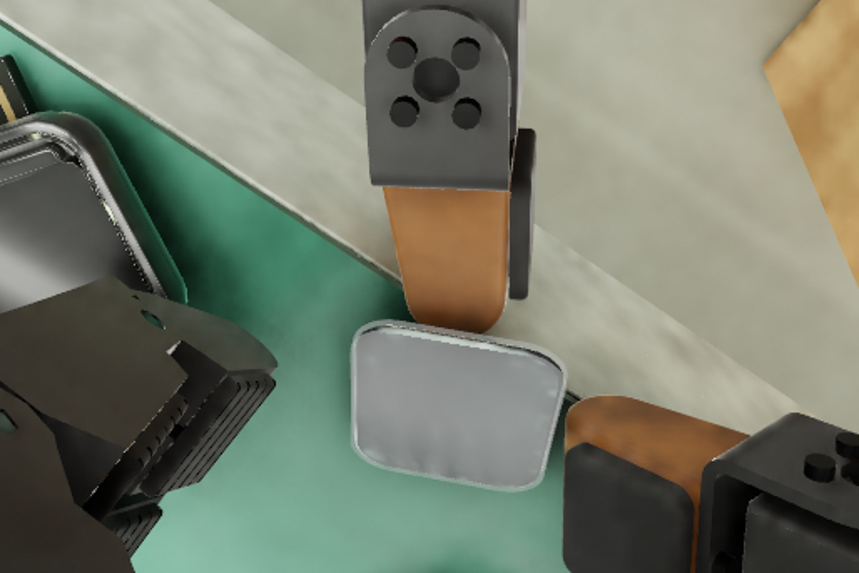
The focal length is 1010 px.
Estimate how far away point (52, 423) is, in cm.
9.2
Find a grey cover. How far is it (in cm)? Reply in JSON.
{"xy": [497, 423], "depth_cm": 16.8}
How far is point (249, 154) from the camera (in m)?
0.171
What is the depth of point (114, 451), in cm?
9.6
